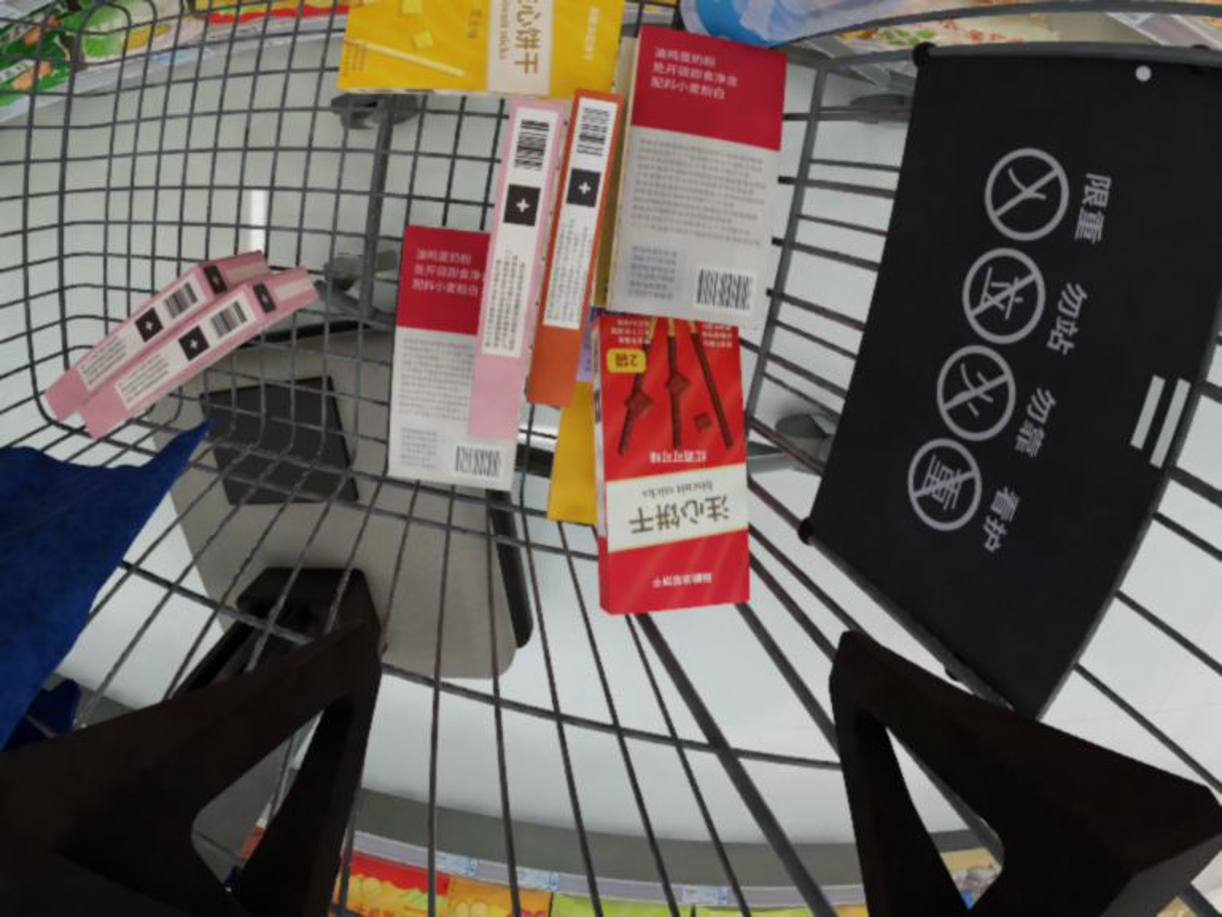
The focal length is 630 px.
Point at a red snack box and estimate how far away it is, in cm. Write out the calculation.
Pixel: (683, 433)
Edge pixels: (595, 465), (746, 460)
Size in the image = sqrt((746 - 595)^2 + (465 - 460)^2) = 151 px
Real size: about 8.3 cm
Distance = focal length * real size / size in the image = 630 * 8.3 / 151 = 34.6 cm
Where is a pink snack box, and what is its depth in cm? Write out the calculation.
Pixel: (505, 384)
Edge pixels: (487, 264), (540, 272)
Size in the image = sqrt((540 - 487)^2 + (272 - 264)^2) = 54 px
Real size: about 2.4 cm
Distance = focal length * real size / size in the image = 630 * 2.4 / 54 = 28.0 cm
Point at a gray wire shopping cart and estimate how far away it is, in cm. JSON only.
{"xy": [982, 454], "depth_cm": 20.3}
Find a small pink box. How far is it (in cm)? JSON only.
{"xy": [180, 295], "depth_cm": 27.2}
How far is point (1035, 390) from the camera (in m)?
0.182
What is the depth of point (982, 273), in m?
0.198
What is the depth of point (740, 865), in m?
1.129
